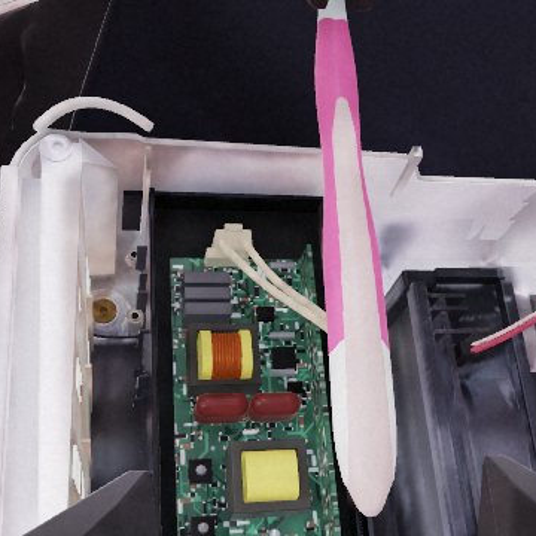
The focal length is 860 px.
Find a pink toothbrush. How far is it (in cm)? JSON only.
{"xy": [367, 423], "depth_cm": 14.5}
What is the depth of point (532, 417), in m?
0.241
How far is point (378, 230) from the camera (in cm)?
33.9
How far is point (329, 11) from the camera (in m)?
0.189
